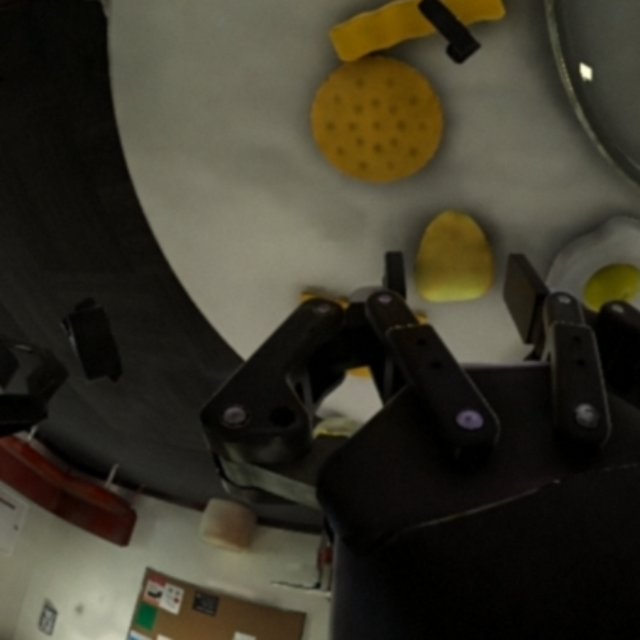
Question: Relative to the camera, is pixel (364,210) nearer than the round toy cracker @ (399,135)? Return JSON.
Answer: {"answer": false}

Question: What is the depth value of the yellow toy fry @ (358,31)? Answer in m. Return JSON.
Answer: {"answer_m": 0.100}

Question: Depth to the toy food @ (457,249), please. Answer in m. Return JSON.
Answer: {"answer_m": 0.158}

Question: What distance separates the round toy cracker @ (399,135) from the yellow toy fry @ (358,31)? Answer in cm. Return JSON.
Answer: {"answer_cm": 4.1}

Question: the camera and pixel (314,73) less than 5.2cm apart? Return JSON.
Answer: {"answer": false}

